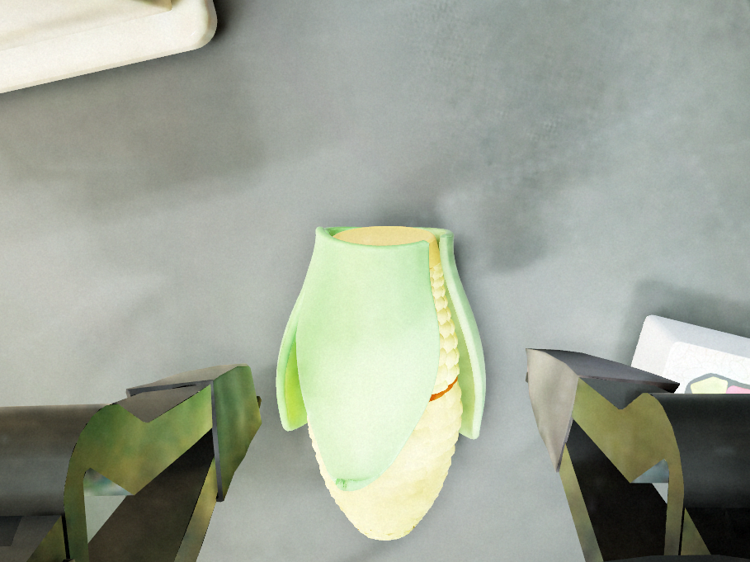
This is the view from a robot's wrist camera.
[INFO] fingertip-to-pixel (61, 119) lateral offset: 0.090m to the left
[INFO] side shift to align with pixel (685, 21): 0.076m to the right
[INFO] pixel (685, 21) depth along approach from the fingertips: 0.032m
[INFO] pixel (61, 119) distance along gripper axis: 0.031m
[INFO] gripper line to pixel (685, 21), vertical (wrist cam): 0.085m up
[INFO] pixel (61, 119) vertical offset from gripper line, end-effector frame: 0.059m up
